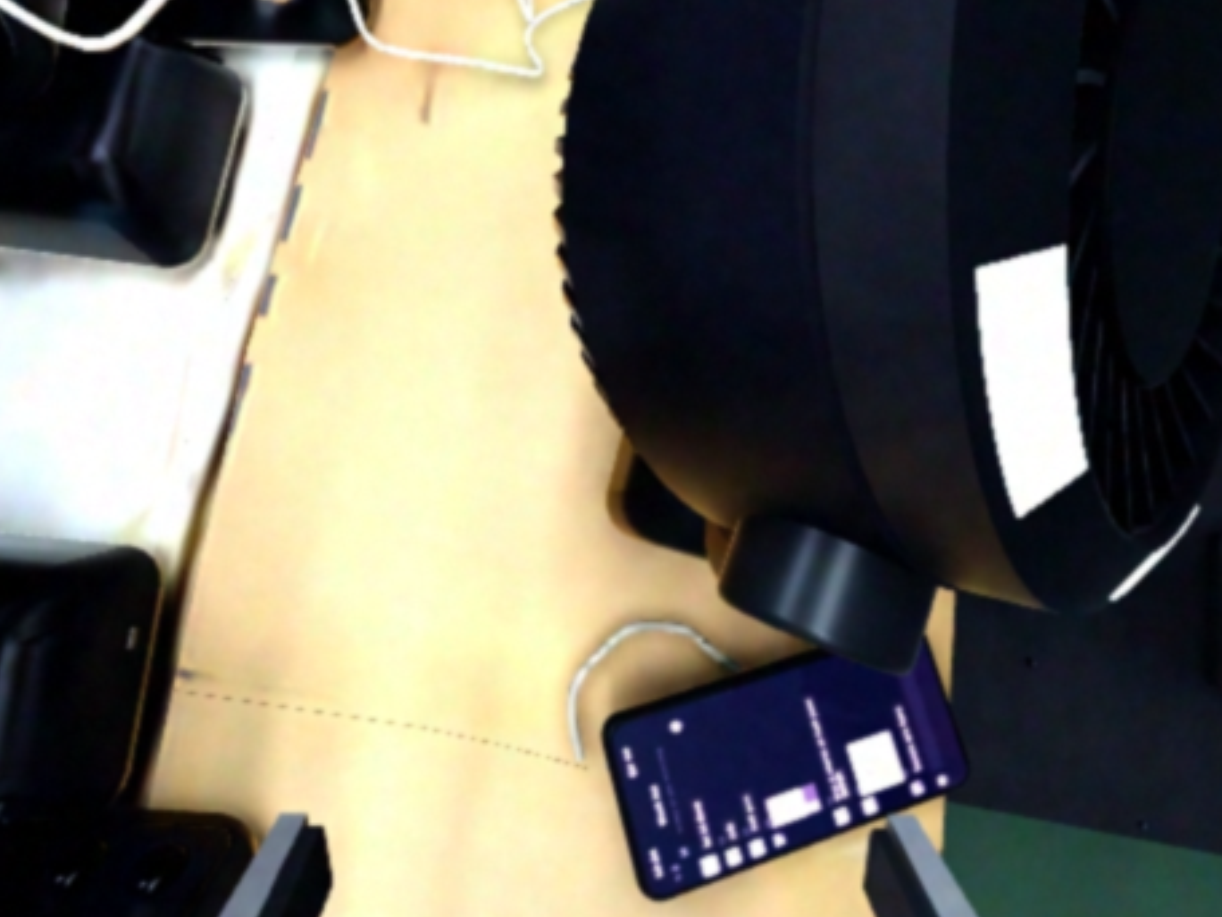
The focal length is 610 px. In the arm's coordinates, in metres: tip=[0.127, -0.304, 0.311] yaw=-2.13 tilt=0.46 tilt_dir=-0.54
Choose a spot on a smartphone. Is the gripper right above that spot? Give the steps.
Smartphone: at (695, 757)
Going straight down, the gripper lands at: (596, 615)
Offset right in the picture ≈ 0.044 m
Offset up in the picture ≈ -0.056 m
Picture right, in the arm's axes = (cos(yaw), sin(yaw)) = (cos(-2.13), sin(-2.13)) = (-0.531, -0.848)
Picture up, in the arm's axes = (-sin(yaw), cos(yaw)) = (0.848, -0.531)
Move = offset right × picture right + offset up × picture up = 0.044 × (-0.531, -0.848) + (-0.056) × (0.848, -0.531) = (-0.071, -0.008) m
Goal = tip + move = (0.127, -0.304) + (-0.071, -0.008) = (0.056, -0.312) m
Distance to move = √((-0.071)² + (-0.008)²) = 0.071 m
Lined up (within 0.02 m)? 0.071 ≥ 0.02, so no
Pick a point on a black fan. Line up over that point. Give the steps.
Black fan: at (960, 127)
Going straight down, the gripper lands at: (596, 615)
Offset right in the picture ≈ 0.043 m
Offset up in the picture ≈ 0.094 m
Picture right, in the arm's axes = (cos(yaw), sin(yaw)) = (cos(-2.13), sin(-2.13)) = (-0.531, -0.848)
Picture up, in the arm's axes = (-sin(yaw), cos(yaw)) = (0.848, -0.531)
Move = offset right × picture right + offset up × picture up = 0.043 × (-0.531, -0.848) + 0.094 × (0.848, -0.531) = (0.057, -0.086) m
Goal = tip + move = (0.127, -0.304) + (0.057, -0.086) = (0.184, -0.390) m
Distance to move = √(0.057² + (-0.086)²) = 0.103 m
Lined up to begin with (within 0.02 m)? 0.103 ≥ 0.02, so no
